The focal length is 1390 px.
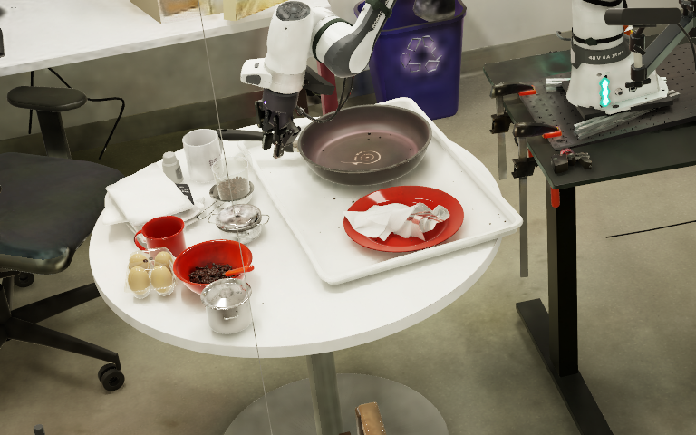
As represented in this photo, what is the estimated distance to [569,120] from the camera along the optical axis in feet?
10.187

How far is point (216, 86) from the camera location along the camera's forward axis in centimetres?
489.0

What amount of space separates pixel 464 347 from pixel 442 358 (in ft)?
0.238

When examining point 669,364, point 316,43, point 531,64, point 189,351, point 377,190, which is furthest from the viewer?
point 189,351

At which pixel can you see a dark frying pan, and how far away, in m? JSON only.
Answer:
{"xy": [341, 140], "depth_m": 3.299}

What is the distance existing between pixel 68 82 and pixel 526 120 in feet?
6.974

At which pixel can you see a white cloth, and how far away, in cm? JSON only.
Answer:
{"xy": [399, 217], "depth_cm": 291.5}

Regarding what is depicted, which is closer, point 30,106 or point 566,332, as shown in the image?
point 566,332

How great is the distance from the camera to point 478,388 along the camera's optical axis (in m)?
3.600

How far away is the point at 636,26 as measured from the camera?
2.276 metres

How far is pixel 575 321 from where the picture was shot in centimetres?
342.2

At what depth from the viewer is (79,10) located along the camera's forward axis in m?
4.084

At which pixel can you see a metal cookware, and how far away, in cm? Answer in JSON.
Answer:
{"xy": [234, 289], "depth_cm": 271.8}

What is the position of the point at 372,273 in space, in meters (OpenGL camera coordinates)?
(0.049, -0.114, -2.827)

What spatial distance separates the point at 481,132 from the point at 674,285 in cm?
105.6

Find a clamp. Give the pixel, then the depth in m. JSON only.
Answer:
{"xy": [568, 157], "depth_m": 2.947}

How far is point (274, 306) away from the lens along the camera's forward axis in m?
2.775

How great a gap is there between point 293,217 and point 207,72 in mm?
1919

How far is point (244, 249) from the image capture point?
286.1cm

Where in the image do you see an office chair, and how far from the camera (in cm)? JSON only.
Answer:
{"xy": [42, 191], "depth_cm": 367.9}

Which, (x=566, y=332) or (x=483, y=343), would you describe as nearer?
(x=566, y=332)

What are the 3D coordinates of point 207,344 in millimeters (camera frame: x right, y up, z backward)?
(-274, -248, -2698)
